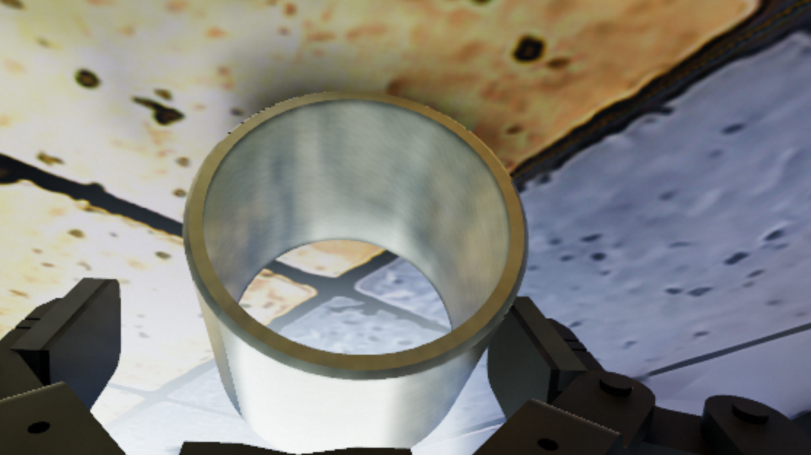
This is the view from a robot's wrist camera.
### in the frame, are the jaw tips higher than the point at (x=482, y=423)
Yes.

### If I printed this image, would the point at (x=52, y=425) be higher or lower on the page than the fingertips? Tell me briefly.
In the image, the point at (x=52, y=425) appears lower than the fingertips.

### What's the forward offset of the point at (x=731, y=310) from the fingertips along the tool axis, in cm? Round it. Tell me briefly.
Close to 7 cm.

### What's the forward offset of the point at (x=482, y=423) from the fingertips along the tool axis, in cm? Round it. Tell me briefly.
Close to 16 cm.

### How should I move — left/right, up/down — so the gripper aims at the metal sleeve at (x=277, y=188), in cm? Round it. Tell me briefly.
About 1 cm left and 3 cm up.

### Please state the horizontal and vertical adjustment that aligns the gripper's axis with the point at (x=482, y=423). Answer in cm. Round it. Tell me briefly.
Go 9 cm right and 14 cm down.

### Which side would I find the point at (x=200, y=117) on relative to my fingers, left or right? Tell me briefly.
Left!

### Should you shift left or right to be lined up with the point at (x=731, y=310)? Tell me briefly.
Easy: right.

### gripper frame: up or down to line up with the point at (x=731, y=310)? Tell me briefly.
It's down.

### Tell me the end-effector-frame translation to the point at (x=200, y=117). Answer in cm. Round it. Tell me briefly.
Move 3 cm left, 5 cm up and 2 cm forward.

